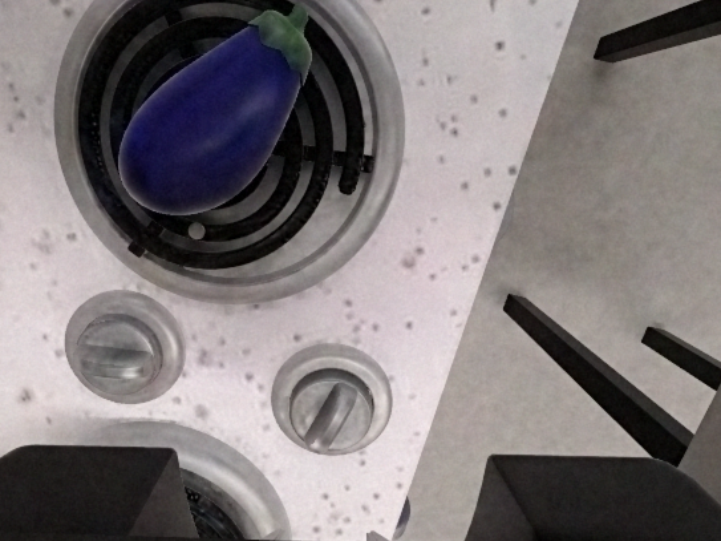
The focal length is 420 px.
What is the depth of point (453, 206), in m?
0.168
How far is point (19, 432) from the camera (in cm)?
20.4
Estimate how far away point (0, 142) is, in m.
0.173
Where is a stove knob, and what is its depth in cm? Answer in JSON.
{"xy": [122, 367], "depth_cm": 17.0}
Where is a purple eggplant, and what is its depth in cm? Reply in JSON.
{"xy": [209, 105], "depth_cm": 11.3}
